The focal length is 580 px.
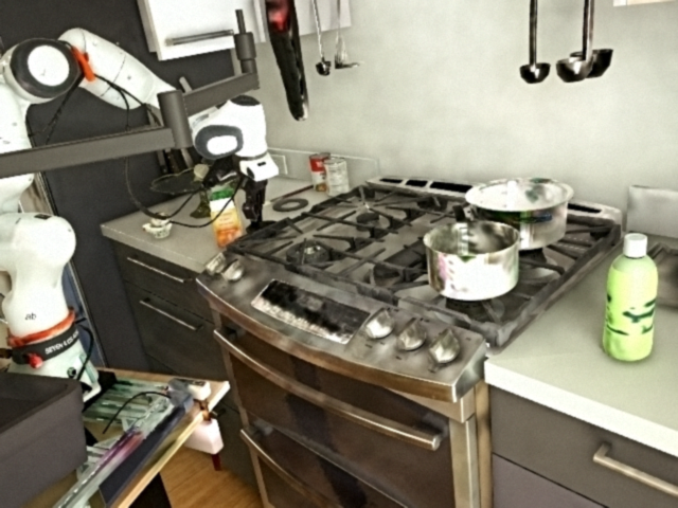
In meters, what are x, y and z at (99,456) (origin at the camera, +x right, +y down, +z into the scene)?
(-0.439, 0.371, 1.060)

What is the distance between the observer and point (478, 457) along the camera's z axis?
3.345ft

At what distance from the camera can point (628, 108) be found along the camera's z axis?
49.32 inches

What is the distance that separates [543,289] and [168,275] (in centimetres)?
104.4

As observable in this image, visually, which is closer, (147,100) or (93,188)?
(147,100)

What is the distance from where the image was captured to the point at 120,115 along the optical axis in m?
1.900

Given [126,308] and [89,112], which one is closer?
[89,112]

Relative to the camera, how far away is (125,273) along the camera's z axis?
1973 mm

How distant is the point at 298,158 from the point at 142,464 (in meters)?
1.292

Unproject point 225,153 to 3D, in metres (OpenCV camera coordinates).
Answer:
(-0.266, -0.234, 1.354)

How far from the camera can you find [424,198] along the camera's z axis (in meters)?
1.607

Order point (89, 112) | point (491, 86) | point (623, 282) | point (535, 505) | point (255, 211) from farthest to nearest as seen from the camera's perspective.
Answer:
point (89, 112) → point (255, 211) → point (491, 86) → point (535, 505) → point (623, 282)

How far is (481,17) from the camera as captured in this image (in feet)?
4.632

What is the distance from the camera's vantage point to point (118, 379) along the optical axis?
1.276 m

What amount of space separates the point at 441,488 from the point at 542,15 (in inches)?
40.88

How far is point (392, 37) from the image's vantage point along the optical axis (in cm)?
161.8

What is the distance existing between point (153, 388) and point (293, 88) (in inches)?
31.71
